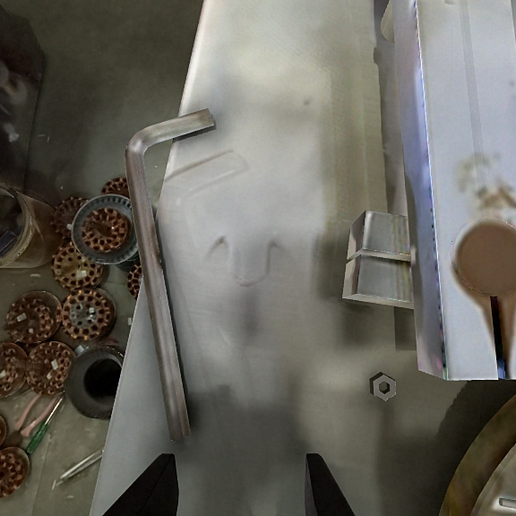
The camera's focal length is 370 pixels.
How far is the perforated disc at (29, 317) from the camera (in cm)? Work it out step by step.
Actual size ≈ 12.9 cm
Endpoints: (7, 317), (61, 317)
Size in pixels = 61 - 7 = 54 px
Depth = focal length × actual size / size in pixels = 370 × 12.9 / 54 = 88.4 cm
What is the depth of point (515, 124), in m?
0.106
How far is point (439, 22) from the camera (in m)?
0.111
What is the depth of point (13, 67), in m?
0.932
